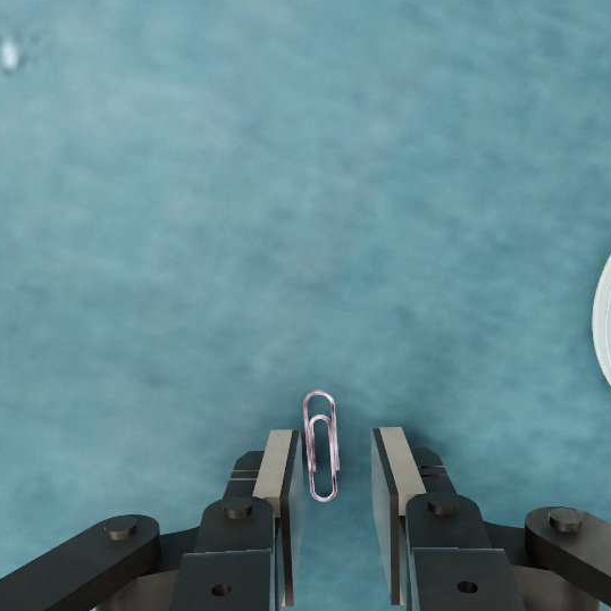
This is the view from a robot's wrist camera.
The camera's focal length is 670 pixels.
The 3D distance between the point at (101, 367) and the point at (15, 432) comes to 2.9 cm.
The point at (284, 65) lies at roughly 14.8 cm from the camera.
Judging by eye, the pinkish-purple paperclip near (326, 394) is 16.0 cm from the camera.
